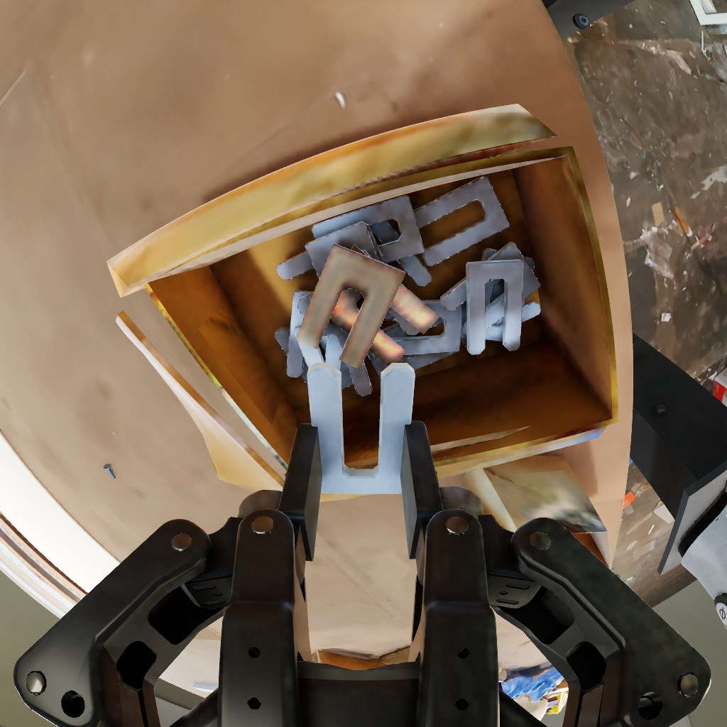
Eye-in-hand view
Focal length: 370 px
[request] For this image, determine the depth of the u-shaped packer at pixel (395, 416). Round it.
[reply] 11 cm
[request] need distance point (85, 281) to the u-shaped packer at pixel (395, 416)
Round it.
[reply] 22 cm
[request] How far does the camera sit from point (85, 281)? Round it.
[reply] 19 cm
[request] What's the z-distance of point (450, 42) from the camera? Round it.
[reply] 14 cm
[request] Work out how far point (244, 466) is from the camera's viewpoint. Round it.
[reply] 16 cm
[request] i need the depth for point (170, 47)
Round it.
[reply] 13 cm
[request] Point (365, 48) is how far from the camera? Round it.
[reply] 14 cm
